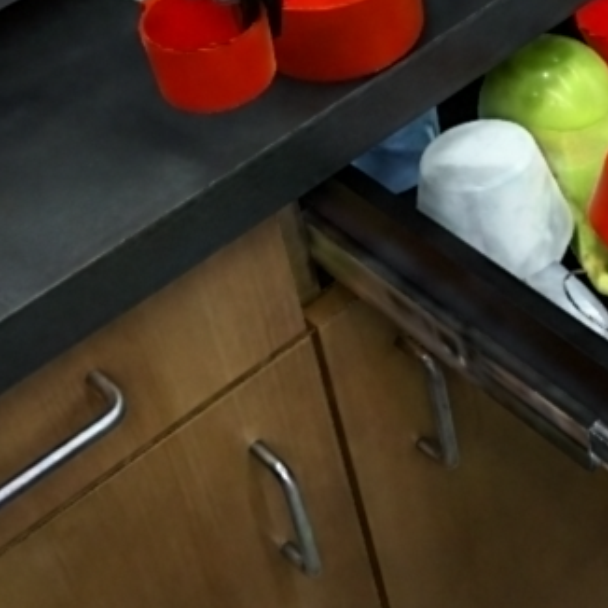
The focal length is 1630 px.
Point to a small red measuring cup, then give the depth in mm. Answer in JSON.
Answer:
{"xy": [221, 75], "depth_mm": 672}

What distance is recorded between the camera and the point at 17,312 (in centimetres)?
72.4

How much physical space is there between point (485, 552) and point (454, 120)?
0.343 meters

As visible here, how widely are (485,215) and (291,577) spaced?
0.303 meters

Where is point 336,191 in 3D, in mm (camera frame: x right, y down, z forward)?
(17, -59, 856)

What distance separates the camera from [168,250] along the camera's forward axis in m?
0.763

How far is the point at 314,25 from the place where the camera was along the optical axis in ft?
2.516

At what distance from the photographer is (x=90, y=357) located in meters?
0.810

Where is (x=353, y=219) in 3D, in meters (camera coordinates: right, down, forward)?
(0.026, -0.045, 0.859)

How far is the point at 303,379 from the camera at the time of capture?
0.924 m

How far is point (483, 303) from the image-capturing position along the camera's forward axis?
789mm

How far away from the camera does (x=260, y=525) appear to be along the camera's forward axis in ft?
3.173

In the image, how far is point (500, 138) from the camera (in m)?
0.843
